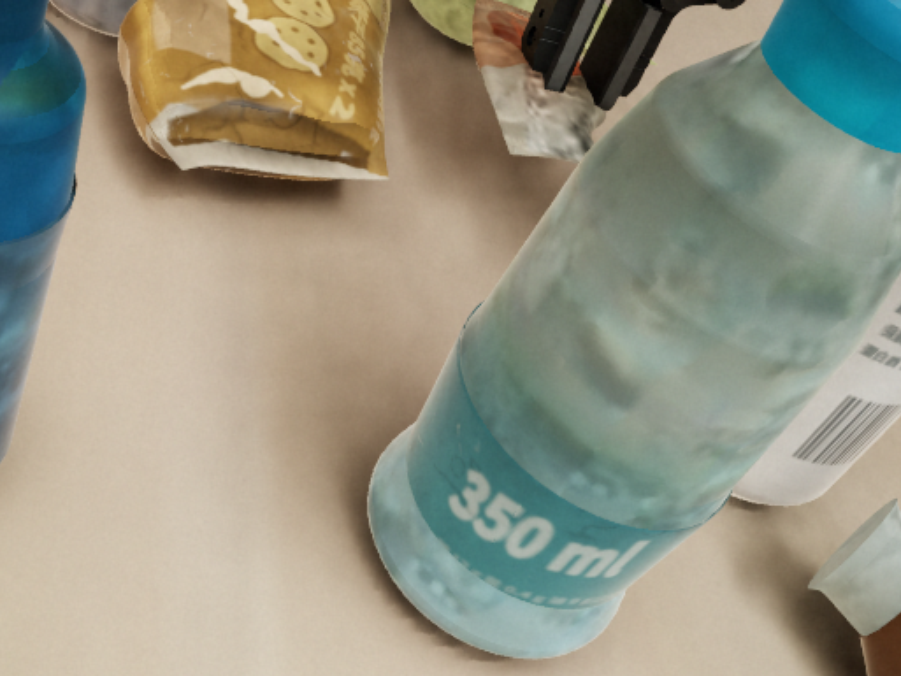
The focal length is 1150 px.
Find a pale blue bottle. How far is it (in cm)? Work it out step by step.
Pixel: (550, 452)
Edge pixels: (509, 266), (765, 451)
Size in pixels = sqrt((765 - 509)^2 + (451 - 266)^2) = 316 px
Physical size: about 6.1 cm
Depth = focal length * physical size / size in pixels = 1150 * 6.1 / 316 = 22.2 cm
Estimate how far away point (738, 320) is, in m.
0.194
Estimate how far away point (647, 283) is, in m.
0.197
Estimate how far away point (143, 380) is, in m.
0.280
